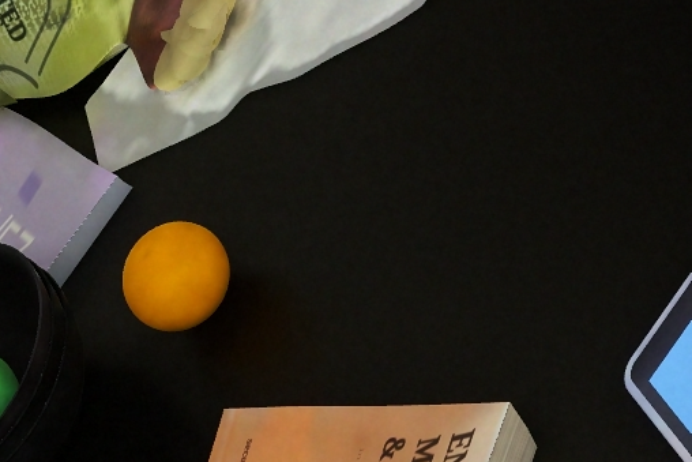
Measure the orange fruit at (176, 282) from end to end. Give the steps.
True size ≈ 7.3 cm
Endpoints: (176, 222), (176, 331)
Apparent size = 331 - 222 = 109 px
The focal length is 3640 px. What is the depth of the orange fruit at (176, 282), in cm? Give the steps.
Distance = focal length · true size / apparent size = 3640 · 7.3 / 109 = 243.8 cm
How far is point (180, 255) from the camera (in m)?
2.424
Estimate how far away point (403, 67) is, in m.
2.456
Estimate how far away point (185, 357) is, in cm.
246.2
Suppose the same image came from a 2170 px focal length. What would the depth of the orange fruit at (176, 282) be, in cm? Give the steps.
Distance = focal length · true size / apparent size = 2170 · 7.3 / 109 = 145.3 cm
